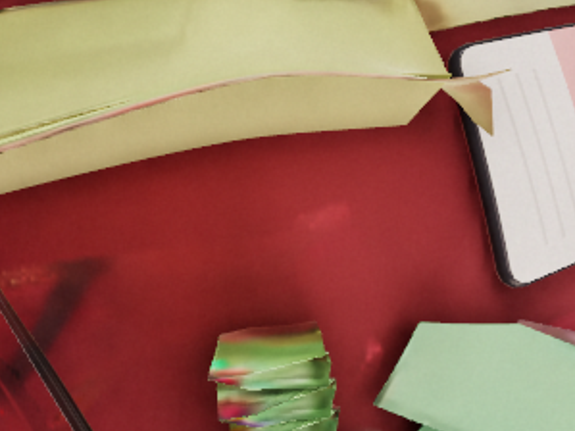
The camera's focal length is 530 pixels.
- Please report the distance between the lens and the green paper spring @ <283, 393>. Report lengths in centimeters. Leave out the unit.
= 14.1
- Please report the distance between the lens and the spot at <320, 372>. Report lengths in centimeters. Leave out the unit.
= 15.0
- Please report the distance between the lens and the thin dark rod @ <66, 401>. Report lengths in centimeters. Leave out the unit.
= 13.4
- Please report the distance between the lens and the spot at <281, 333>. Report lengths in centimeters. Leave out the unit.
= 16.2
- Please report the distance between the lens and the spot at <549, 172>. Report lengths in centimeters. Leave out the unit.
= 16.0
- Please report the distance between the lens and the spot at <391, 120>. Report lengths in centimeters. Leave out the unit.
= 15.8
